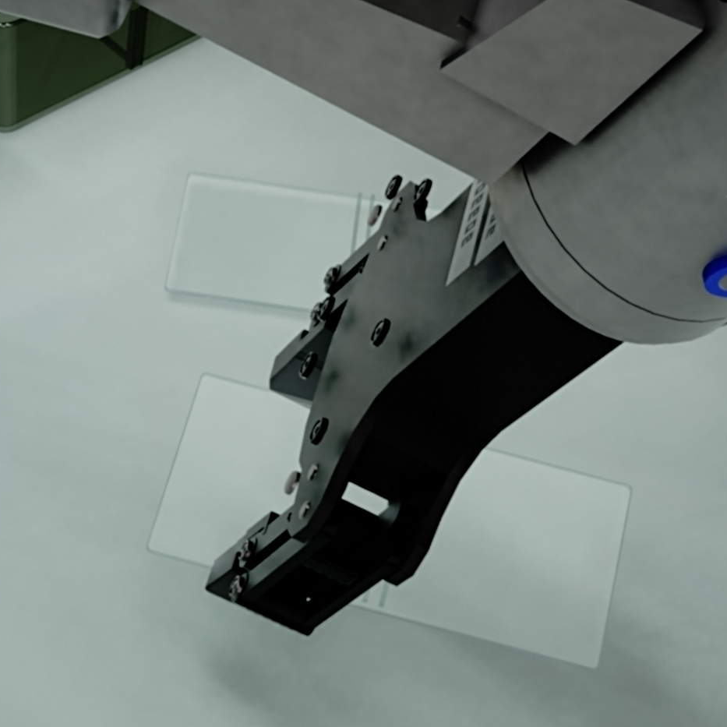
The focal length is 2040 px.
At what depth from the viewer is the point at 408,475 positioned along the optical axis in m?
0.418

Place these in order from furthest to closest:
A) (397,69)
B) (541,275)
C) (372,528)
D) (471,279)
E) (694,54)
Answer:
1. (372,528)
2. (471,279)
3. (541,275)
4. (397,69)
5. (694,54)

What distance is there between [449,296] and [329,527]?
5.5cm

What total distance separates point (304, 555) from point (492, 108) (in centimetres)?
12.4

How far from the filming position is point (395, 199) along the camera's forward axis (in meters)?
0.458

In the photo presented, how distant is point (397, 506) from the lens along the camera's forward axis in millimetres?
424

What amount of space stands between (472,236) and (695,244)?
0.061 m

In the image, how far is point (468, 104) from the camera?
1.094 ft

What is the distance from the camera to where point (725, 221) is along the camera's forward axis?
1.058ft

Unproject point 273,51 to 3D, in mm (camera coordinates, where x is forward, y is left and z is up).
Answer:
(335, 15, 51)

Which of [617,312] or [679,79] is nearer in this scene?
[679,79]

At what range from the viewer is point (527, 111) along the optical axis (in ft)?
1.077

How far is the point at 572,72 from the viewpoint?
1.043ft

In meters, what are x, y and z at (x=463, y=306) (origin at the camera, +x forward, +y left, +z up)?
(0.380, -0.019, 0.011)

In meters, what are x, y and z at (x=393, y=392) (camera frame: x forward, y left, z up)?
(0.402, -0.006, -0.006)

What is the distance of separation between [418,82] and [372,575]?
126 millimetres

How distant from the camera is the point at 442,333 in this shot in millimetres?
384

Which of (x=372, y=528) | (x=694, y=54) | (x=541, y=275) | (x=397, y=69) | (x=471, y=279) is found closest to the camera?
(x=694, y=54)

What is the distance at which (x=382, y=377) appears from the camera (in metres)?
0.406

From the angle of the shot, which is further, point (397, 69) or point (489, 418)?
point (489, 418)

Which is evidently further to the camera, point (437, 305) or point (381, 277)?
point (381, 277)

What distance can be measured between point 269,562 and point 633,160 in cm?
14.7

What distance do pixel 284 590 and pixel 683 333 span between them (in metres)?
0.129
